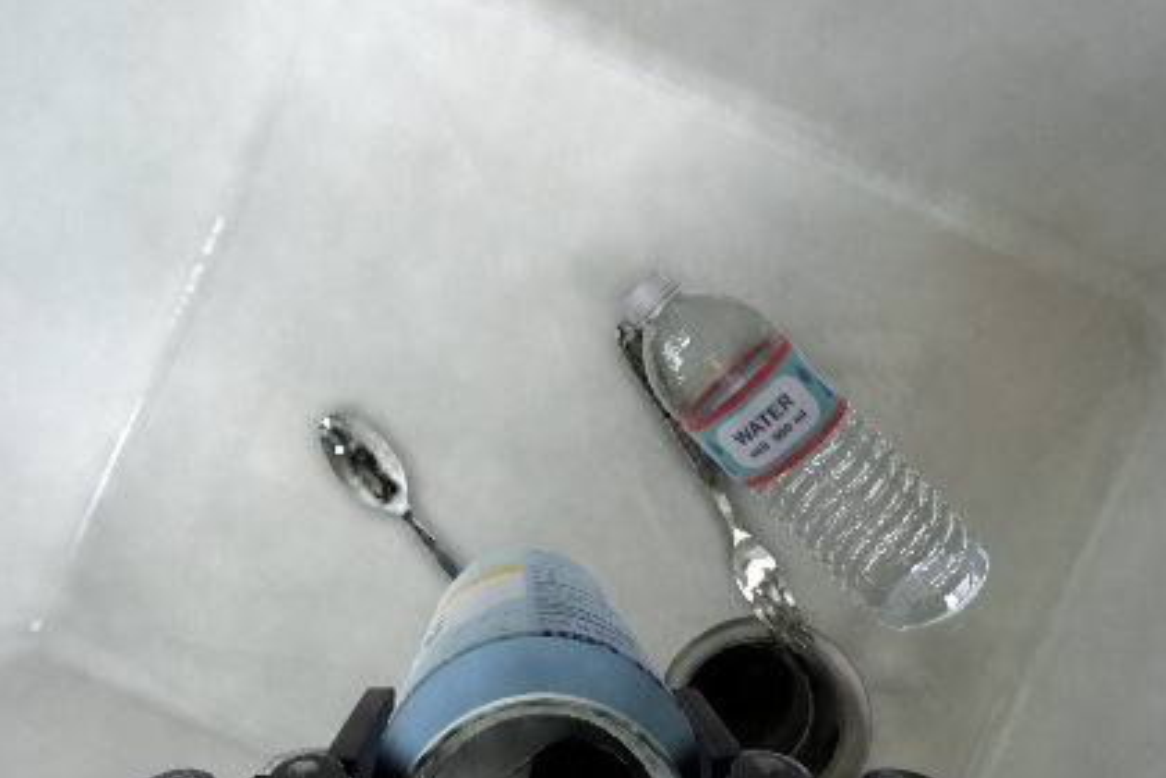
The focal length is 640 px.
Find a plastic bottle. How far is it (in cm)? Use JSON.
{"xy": [807, 419], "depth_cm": 27.0}
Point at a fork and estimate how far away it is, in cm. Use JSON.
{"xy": [749, 566], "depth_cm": 33.1}
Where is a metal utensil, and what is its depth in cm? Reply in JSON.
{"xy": [361, 474], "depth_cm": 32.3}
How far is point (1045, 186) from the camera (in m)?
0.286
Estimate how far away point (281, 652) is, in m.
0.325
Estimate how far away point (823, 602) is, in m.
0.336
